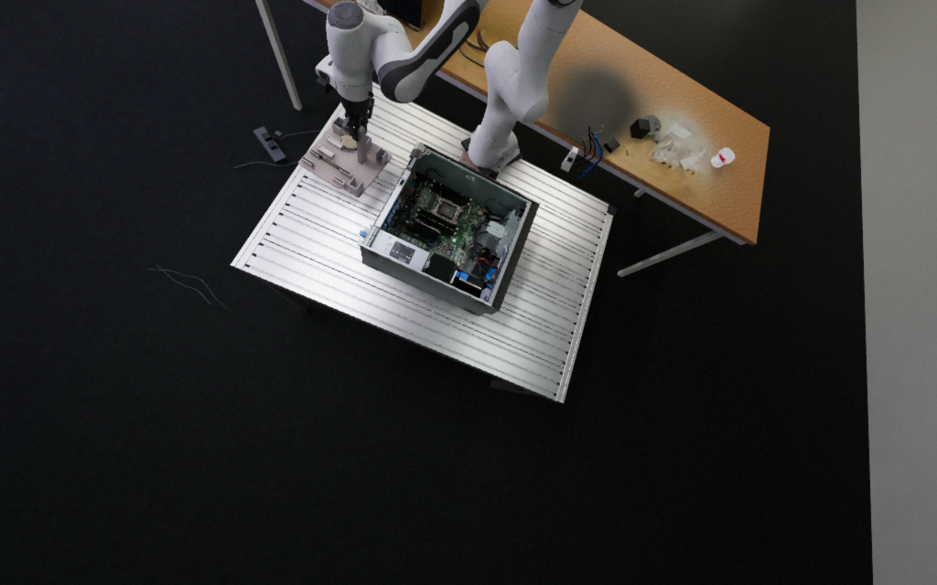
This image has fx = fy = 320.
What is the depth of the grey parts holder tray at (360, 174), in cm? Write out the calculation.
Physical span ≈ 22.0 cm
Edges: (321, 137), (373, 180)
Apparent span = √((373 - 321)² + (180 - 137)²) = 67 px
Distance = focal length × physical span / apparent span = 320 × 22.0 / 67 = 105.1 cm
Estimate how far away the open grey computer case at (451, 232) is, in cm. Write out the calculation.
Physical span ≈ 45.2 cm
Edges: (387, 200), (516, 265)
Apparent span = √((516 - 387)² + (265 - 200)²) = 144 px
Distance = focal length × physical span / apparent span = 320 × 45.2 / 144 = 100.4 cm
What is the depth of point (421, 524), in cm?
162.4
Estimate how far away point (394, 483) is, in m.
1.639
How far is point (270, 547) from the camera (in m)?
1.461
